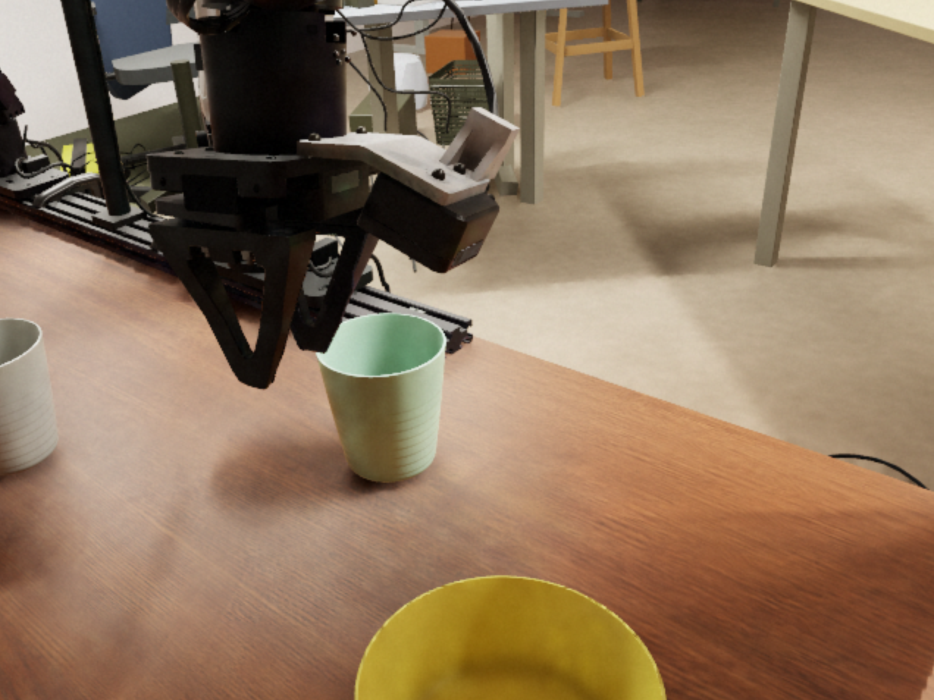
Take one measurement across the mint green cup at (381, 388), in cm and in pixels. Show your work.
Actual size ≈ 10.3 cm
Edge pixels: (381, 314), (381, 480)
Size in the image = 480 - 314 = 166 px
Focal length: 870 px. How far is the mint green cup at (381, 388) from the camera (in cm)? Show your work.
Distance = focal length * actual size / size in the image = 870 * 10.3 / 166 = 54.0 cm
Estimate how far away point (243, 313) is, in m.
0.75
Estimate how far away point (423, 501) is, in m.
0.51
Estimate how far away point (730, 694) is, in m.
0.38
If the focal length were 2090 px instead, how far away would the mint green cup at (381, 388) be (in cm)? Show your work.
Distance = focal length * actual size / size in the image = 2090 * 10.3 / 166 = 129.7 cm
